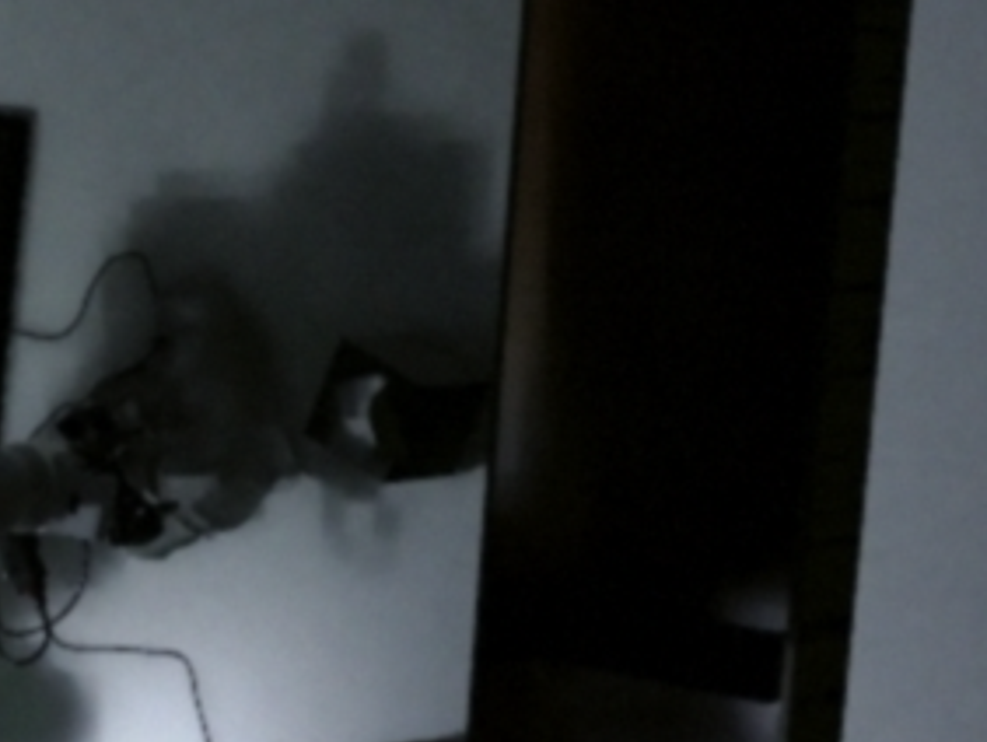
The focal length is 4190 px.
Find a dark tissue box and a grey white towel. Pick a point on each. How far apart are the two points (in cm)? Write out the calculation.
Dark tissue box: pixel (421, 383), depth ~ 400.9 cm
Grey white towel: pixel (197, 439), depth ~ 422.7 cm
Difference across the image ~ 21.9 cm
Depth difference = 422.7 - 400.9 = 21.8 cm
Straight-line distance = sqrt(difference across the image**2 + depth difference**2) = sqrt(21.9**2 + 21.8**2) = 30.9 cm
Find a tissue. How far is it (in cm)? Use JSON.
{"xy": [358, 418], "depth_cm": 403.9}
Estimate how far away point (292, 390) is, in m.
4.247
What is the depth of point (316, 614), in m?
4.232
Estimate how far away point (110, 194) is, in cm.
438.9
